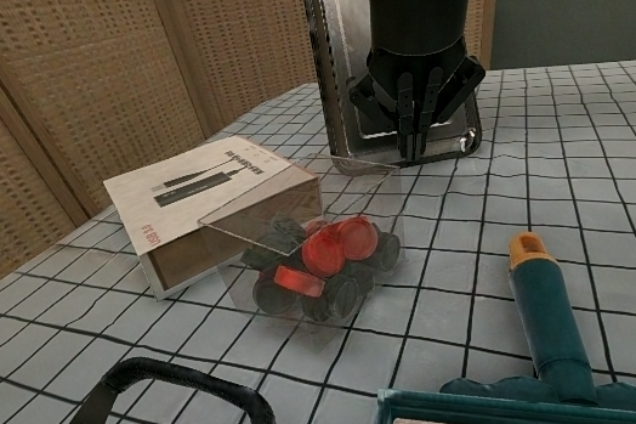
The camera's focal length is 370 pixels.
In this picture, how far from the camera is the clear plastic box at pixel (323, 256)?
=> 21.3 cm from the camera.
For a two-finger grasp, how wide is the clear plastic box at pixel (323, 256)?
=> Looks like 13.9 cm.
